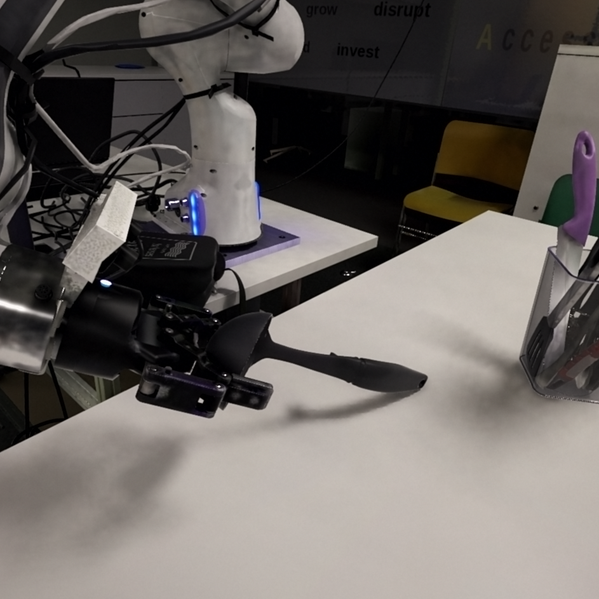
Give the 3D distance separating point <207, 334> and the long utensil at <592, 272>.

Roughly 41.3 cm

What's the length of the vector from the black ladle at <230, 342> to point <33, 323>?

Roughly 14.2 cm

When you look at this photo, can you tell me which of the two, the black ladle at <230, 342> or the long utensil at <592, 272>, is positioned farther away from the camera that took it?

The long utensil

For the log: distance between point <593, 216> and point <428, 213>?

Roughly 68.5 cm

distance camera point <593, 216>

Roughly 164.5 cm

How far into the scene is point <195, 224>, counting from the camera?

Roughly 85.6 cm

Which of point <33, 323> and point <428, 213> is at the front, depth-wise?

Point <33, 323>

